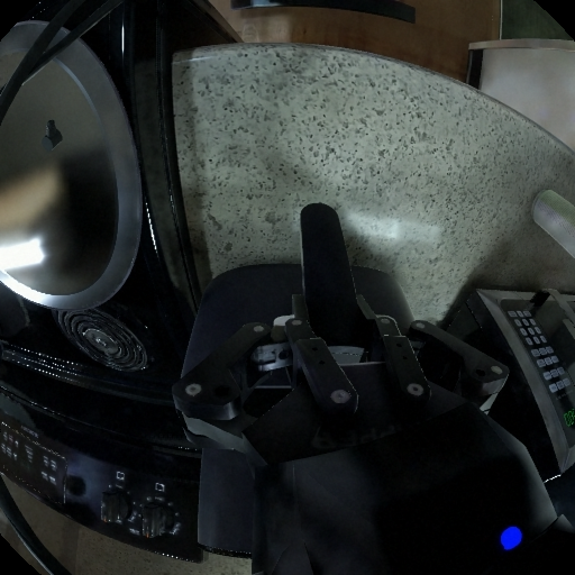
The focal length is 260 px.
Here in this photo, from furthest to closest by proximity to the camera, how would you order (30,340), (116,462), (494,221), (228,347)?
(30,340) → (116,462) → (494,221) → (228,347)

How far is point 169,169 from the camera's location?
19.6cm

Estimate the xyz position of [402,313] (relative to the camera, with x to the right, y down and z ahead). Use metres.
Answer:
(0.111, 0.025, 0.233)

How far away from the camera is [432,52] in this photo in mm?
630

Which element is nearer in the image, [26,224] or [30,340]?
[26,224]

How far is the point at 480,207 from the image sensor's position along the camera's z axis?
23.3cm

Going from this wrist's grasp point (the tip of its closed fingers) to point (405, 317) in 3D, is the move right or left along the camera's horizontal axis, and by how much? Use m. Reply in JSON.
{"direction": "right", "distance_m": 0.088}

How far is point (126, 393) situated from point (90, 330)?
6.77 inches

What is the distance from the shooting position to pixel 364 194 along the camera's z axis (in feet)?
0.768

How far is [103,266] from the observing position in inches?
7.89

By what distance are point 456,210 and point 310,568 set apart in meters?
0.311

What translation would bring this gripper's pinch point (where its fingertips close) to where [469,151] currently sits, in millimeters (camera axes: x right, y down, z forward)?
(158, -152, 20)

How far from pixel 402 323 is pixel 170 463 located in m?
0.386

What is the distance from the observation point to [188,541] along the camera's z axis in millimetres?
230

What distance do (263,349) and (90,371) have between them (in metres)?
0.456

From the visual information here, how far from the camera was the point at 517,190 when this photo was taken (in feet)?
0.695

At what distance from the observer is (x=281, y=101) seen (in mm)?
177

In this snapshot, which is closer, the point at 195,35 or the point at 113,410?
the point at 195,35

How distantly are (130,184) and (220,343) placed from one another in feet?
0.458

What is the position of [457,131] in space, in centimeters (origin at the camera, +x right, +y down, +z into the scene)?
(16.4, -15.0, 18.2)

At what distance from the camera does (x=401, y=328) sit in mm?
131

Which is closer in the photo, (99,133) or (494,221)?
(99,133)

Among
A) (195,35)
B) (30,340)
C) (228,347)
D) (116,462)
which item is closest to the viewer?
(228,347)

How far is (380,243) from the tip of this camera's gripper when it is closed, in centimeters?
13.8

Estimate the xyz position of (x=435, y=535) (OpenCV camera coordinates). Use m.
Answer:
(0.021, 0.034, 0.020)

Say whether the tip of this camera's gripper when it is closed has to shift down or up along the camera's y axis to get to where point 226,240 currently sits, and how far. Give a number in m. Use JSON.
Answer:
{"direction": "up", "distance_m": 0.063}

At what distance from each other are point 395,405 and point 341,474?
4.4 cm
